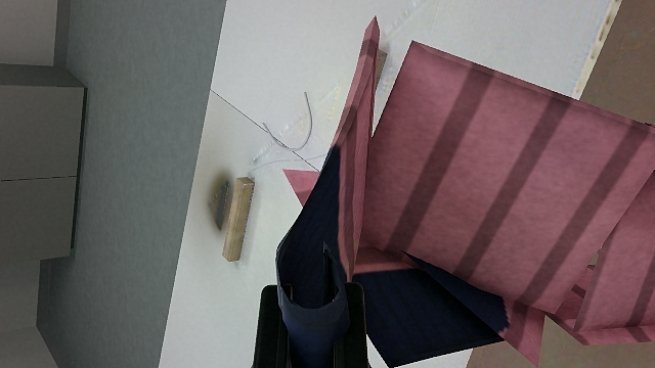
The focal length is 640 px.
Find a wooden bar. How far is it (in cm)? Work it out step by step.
Pixel: (236, 212)
Endpoints: (229, 261), (246, 176)
Span in the image = √((246 - 229)² + (261 - 176)²) = 87 px
Real span ≈ 18.5 cm
Depth = focal length · real span / span in the image = 640 · 18.5 / 87 = 136.1 cm
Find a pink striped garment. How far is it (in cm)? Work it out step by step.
Pixel: (434, 207)
Endpoints: (465, 59), (465, 349)
Span in the image = 349 - 59 = 290 px
Real span ≈ 9.7 cm
Depth = focal length · real span / span in the image = 640 · 9.7 / 290 = 21.4 cm
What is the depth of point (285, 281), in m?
0.14
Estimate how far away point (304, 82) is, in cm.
113.5
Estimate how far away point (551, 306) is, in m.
0.23
